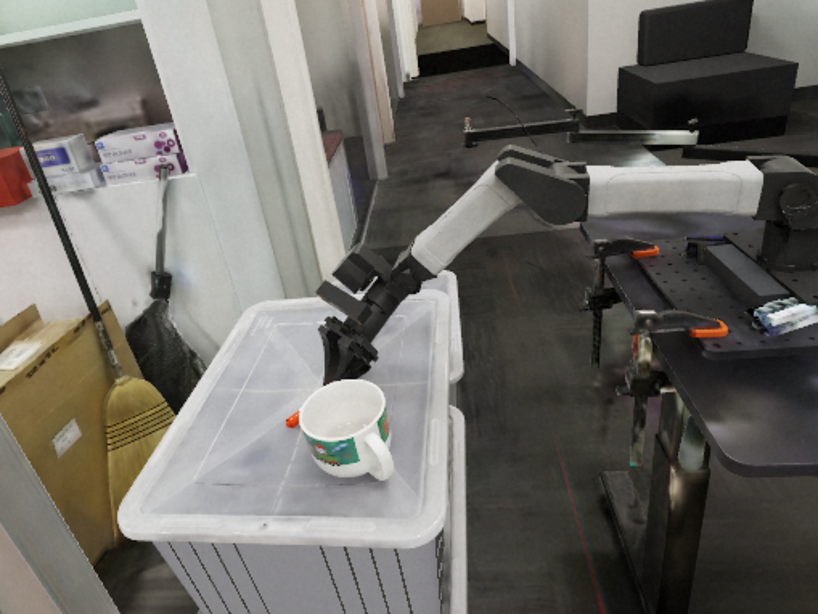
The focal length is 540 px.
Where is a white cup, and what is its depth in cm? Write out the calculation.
Position in the image: (328, 426)
Opposite edges: (341, 381), (349, 477)
Span in the image = √((349 − 341)² + (477 − 381)²) = 96 px
True span ≈ 13.4 cm
Depth = focal length × true span / span in the image = 540 × 13.4 / 96 = 75.4 cm
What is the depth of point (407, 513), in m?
0.662
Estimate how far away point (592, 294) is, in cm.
87.6
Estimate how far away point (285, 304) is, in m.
1.169
